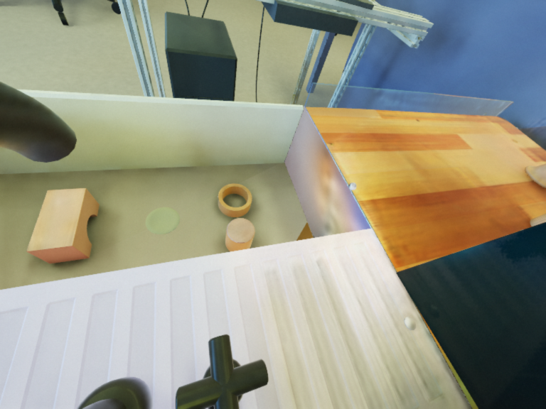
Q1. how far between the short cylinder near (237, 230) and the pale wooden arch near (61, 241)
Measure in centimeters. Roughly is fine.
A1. Roughly 14 centimetres

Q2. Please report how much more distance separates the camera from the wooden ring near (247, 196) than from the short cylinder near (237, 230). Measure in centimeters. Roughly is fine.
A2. Roughly 5 centimetres

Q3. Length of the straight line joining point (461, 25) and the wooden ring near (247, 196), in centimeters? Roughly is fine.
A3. Roughly 64 centimetres

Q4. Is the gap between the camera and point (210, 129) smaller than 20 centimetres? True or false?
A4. False

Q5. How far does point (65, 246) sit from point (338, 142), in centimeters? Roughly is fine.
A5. Roughly 26 centimetres

